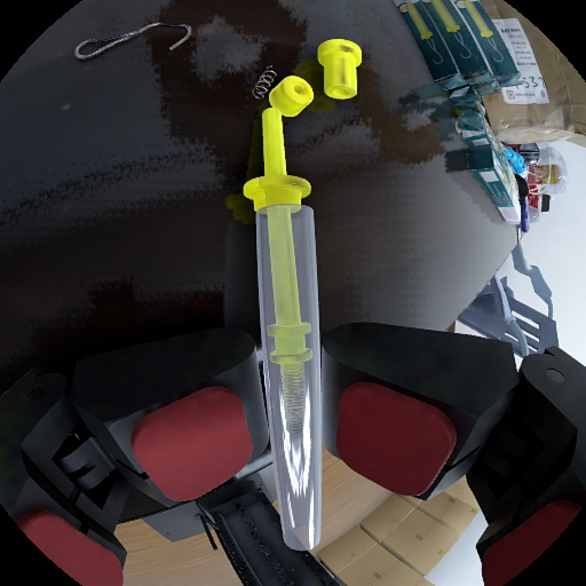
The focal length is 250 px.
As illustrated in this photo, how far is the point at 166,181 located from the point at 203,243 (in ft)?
0.083

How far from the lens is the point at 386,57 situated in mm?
117

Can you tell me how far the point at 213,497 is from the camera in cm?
42.5

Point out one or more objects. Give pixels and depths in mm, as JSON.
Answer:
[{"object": "packed box", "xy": [466, 71], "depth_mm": 125}, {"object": "yellow rod", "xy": [276, 165], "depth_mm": 76}, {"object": "clear tube", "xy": [297, 446], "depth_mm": 70}]

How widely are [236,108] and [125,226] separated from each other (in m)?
0.061

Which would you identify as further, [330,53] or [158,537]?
[158,537]

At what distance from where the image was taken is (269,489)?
52.7 cm

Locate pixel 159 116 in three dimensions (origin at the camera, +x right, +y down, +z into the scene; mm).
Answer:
(-47, -62, 63)

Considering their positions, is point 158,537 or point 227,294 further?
point 158,537

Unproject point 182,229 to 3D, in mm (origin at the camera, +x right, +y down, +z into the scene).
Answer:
(-37, -21, 75)

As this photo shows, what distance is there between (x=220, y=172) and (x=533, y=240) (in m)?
1.890

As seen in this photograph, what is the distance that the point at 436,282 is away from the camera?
168 millimetres

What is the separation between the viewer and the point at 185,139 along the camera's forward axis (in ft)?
0.229

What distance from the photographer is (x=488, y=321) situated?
811mm

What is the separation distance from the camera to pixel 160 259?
0.073 m

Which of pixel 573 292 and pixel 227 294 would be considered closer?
pixel 227 294

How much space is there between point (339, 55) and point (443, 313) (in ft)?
0.644

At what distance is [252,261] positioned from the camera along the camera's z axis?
9.0 centimetres
